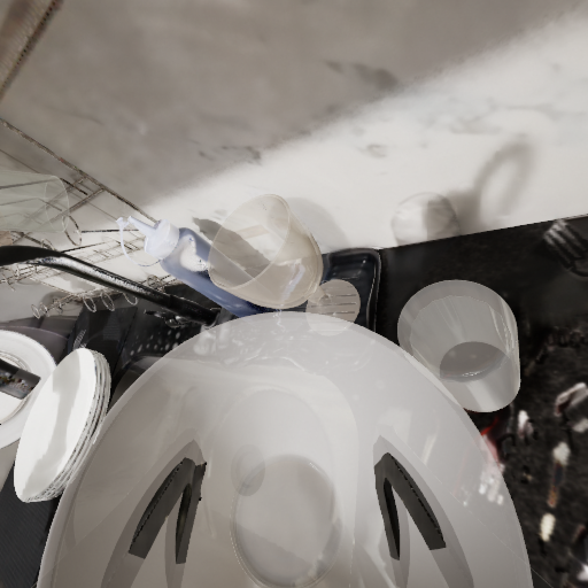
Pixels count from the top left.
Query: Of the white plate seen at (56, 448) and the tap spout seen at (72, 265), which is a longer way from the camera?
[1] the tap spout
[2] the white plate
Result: [2] the white plate
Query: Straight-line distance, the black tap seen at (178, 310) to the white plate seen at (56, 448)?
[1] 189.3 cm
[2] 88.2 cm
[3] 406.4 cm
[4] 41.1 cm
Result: [4] 41.1 cm
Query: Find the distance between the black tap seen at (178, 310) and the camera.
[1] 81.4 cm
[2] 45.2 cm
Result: [2] 45.2 cm
